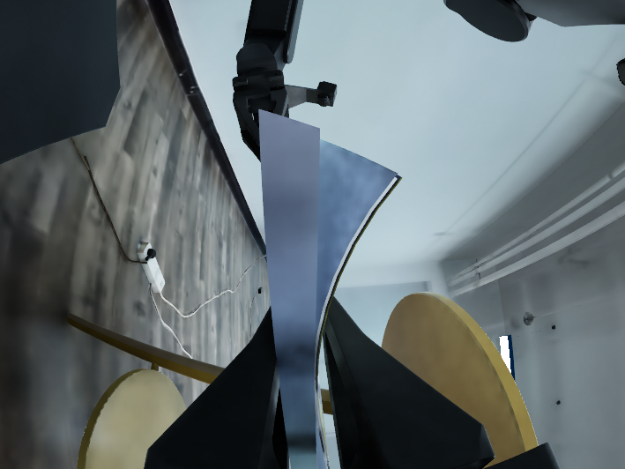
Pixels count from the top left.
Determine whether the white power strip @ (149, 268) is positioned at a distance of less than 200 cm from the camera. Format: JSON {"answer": true}
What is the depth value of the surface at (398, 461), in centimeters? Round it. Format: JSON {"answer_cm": 4}
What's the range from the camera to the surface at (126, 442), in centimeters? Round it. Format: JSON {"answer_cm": 31}
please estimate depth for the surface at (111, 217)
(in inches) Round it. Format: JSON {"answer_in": 30}
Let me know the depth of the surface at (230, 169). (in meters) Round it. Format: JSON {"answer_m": 1.97}
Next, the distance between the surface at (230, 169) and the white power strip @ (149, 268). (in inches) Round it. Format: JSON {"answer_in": 47}
